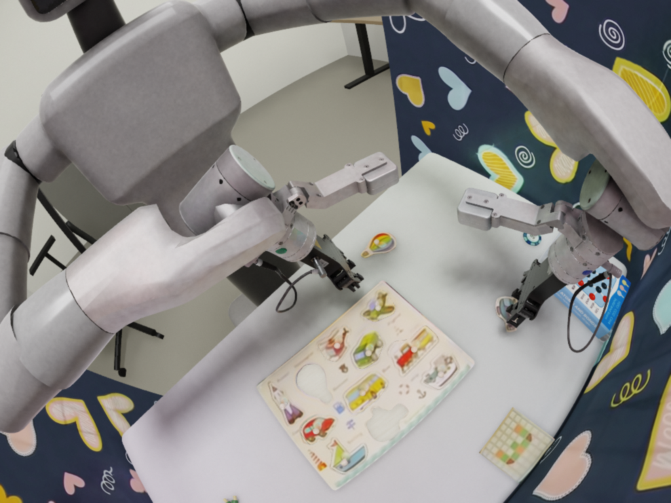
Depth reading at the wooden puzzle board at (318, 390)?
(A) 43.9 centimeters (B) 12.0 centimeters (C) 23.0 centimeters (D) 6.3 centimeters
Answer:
A
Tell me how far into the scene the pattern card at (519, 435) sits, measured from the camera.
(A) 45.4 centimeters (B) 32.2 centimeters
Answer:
B
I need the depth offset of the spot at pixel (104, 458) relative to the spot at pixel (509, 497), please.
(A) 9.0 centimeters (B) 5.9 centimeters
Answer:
B
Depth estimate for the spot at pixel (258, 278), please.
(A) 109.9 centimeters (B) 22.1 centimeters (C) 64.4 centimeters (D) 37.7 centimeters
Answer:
C
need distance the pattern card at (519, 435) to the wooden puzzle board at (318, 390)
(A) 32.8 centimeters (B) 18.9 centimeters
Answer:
A
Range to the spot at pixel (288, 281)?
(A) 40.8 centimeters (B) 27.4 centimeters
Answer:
A
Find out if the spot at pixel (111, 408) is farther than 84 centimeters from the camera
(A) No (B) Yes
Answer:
A
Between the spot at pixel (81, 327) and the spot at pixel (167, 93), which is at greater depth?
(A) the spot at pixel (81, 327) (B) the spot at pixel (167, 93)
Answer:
B
